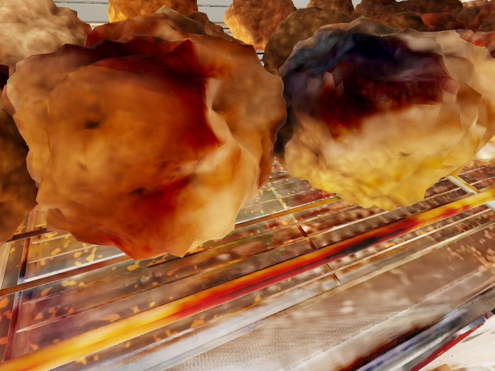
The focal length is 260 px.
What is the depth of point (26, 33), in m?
0.135
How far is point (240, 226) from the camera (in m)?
0.111
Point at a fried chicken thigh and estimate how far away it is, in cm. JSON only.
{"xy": [395, 102], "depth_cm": 8.4}
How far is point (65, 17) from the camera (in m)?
0.155
